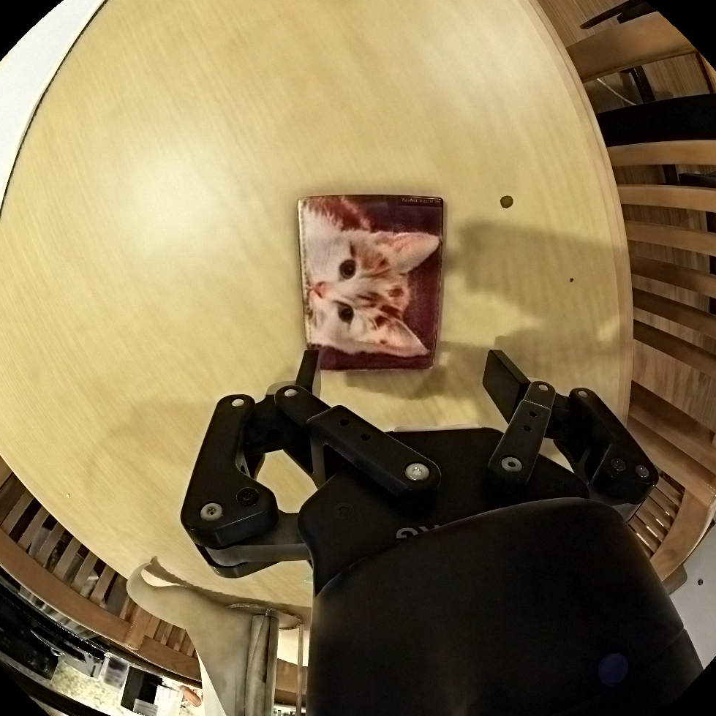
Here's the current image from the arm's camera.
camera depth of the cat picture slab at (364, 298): 16.9 cm
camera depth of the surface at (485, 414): 21.6 cm
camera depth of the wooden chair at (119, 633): 32.8 cm
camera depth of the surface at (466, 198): 15.5 cm
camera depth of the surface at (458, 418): 21.6 cm
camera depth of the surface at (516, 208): 15.7 cm
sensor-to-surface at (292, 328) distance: 18.3 cm
